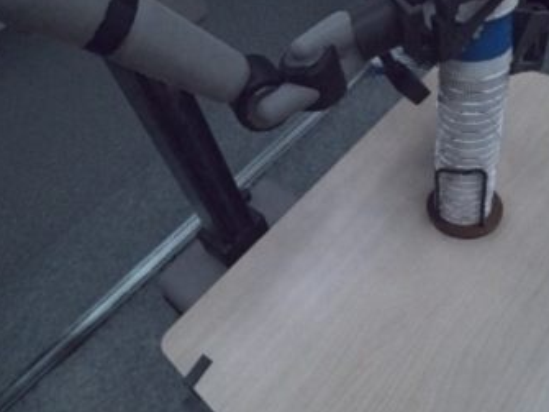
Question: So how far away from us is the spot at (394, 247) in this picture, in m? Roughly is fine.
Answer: 0.71 m.

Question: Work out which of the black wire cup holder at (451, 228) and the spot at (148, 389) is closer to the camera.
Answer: The black wire cup holder at (451, 228).

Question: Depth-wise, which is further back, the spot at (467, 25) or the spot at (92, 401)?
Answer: The spot at (92, 401).

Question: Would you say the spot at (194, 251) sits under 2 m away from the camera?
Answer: Yes.

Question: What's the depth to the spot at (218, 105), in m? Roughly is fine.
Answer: 2.12 m.

